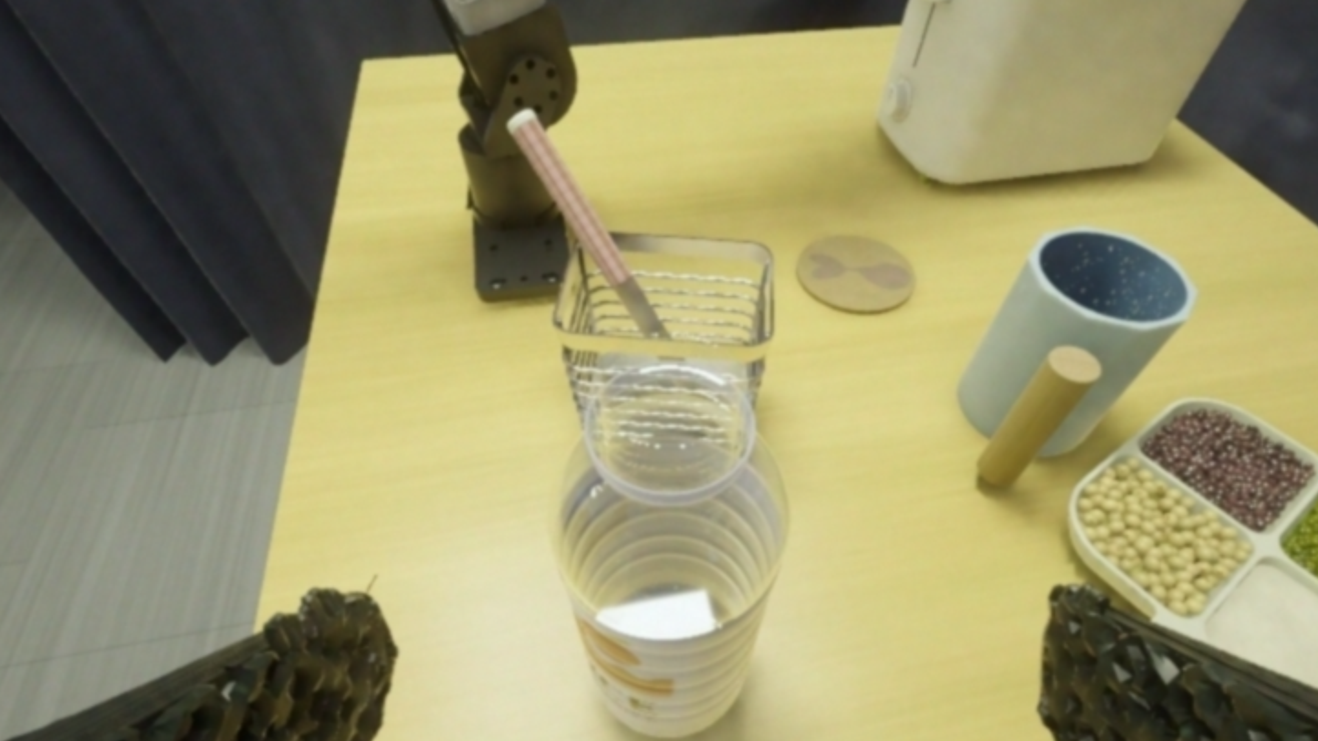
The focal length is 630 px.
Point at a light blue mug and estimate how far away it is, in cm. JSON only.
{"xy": [1034, 344], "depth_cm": 33.7}
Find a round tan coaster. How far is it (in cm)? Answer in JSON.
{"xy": [858, 278], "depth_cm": 47.8}
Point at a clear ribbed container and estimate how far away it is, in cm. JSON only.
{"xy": [687, 528], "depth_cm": 16.0}
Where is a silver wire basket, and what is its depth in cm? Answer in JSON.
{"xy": [630, 243], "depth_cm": 34.6}
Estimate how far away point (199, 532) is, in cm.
116.5
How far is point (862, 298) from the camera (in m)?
0.465
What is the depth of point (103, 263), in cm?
124.1
